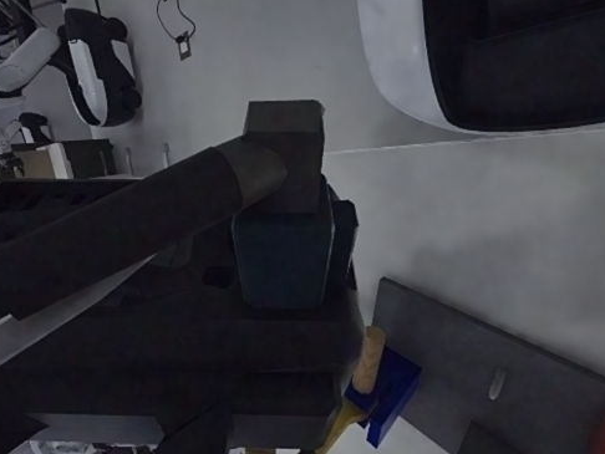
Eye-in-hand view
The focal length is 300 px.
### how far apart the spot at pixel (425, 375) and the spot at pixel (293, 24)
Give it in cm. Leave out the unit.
119.4

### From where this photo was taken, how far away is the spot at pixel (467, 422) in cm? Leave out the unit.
26.7

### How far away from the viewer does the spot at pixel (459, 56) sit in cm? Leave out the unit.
56.9

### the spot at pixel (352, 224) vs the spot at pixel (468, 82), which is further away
spot at pixel (468, 82)

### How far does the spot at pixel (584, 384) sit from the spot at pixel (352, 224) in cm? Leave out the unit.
26.0

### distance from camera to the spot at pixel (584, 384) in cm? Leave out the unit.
20.5

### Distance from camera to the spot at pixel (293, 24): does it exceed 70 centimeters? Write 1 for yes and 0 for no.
1

